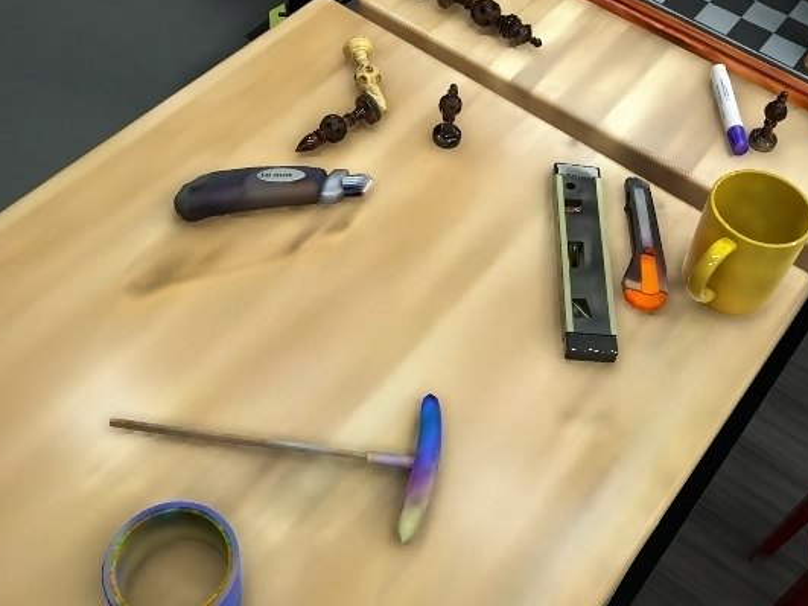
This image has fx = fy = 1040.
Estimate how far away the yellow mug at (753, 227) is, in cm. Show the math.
Actual span: about 12.7 cm
Opposite edges: (720, 313), (775, 175)
Apparent span = sqrt((775 - 720)^2 + (313 - 175)^2) = 149 px
Distance = focal length * actual span / apparent span = 1040 * 12.7 / 149 = 88.6 cm
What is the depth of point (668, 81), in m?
1.100
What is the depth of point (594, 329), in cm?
86.4
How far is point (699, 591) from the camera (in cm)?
178.1
